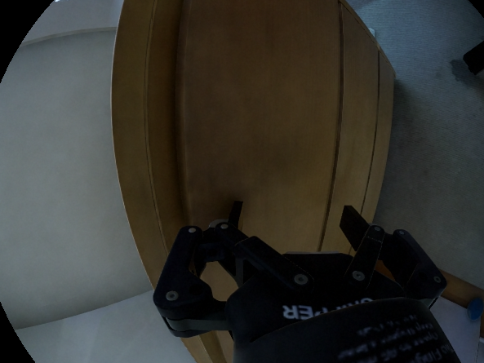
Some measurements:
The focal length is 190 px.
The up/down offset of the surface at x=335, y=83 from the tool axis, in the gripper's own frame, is 12.8 cm up.
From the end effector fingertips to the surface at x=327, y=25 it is 22.8 cm.
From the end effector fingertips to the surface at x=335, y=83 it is 17.4 cm.
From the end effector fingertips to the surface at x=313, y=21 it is 20.6 cm.
